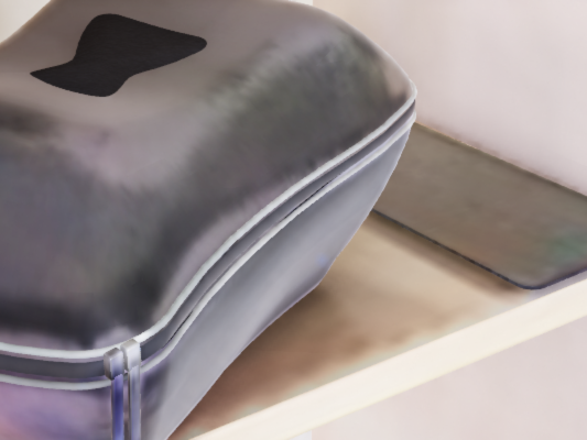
quick q: pixel (450, 59) farther from cam than pixel (393, 380)?
[A] Yes
[B] No
[A] Yes
quick q: pixel (138, 176) farther from cam than pixel (530, 83)?
[A] No
[B] Yes
[A] No
Please report the distance between the lens and pixel (376, 146).
[A] 79.8 cm
[B] 156.8 cm
[C] 606.0 cm
[D] 308.3 cm
[A] 79.8 cm
From the viewpoint of this shot, is pixel (467, 293) under 61 cm away?
[A] No
[B] Yes
[A] No
What's the depth to pixel (585, 121)?
[A] 764.5 cm
[B] 185.9 cm
[C] 377.0 cm
[D] 91.7 cm
[D] 91.7 cm
Could you tell me how far apart pixel (450, 59) and pixel (467, 293) really are?
[A] 4.5 cm
[B] 10.6 cm
[C] 16.4 cm
[D] 6.9 cm
[C] 16.4 cm
Estimate how far pixel (393, 380) lies from pixel (138, 176) in the physical scene.
[A] 58.4 cm
[B] 25.6 cm
[C] 38.6 cm
[D] 16.9 cm
[D] 16.9 cm
